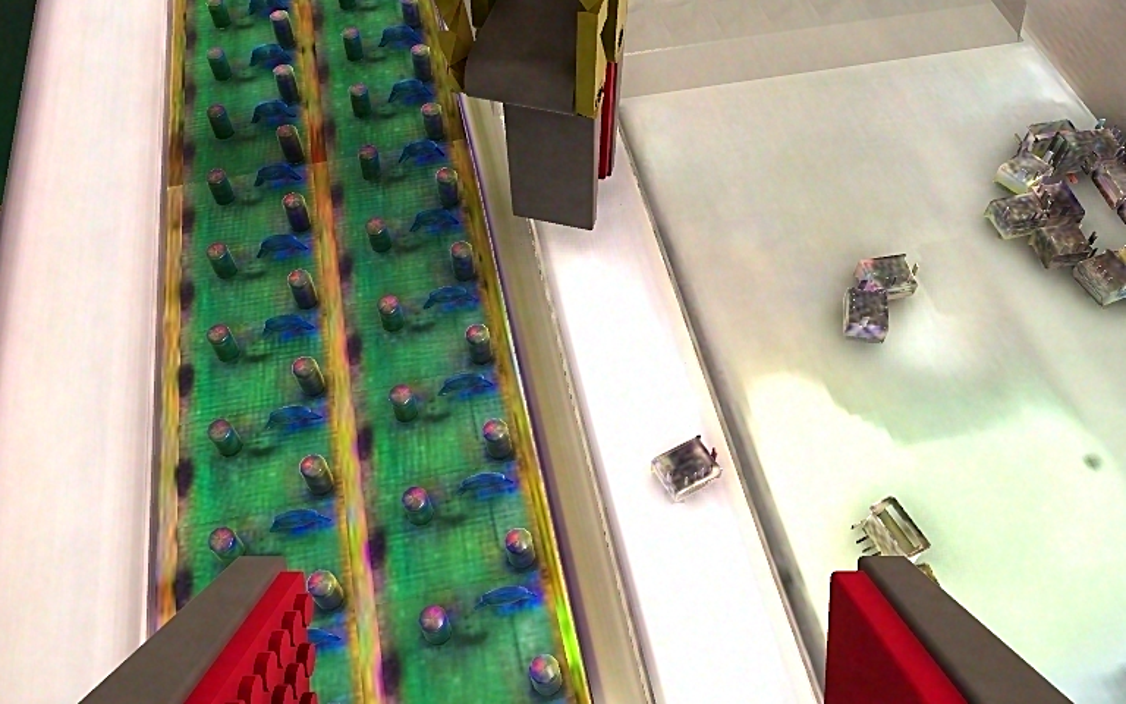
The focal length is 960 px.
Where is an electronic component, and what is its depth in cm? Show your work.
Pixel: (1110, 270)
Edges: (1088, 293), (1120, 261)
Apparent span = sqrt((1120 - 1088)^2 + (293 - 261)^2) = 45 px
True span: about 1.3 cm
Distance from the camera = focal length * true span / apparent span = 960 * 1.3 / 45 = 27.7 cm
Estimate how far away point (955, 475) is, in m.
0.24
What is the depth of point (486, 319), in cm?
27.4
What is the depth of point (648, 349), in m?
0.26
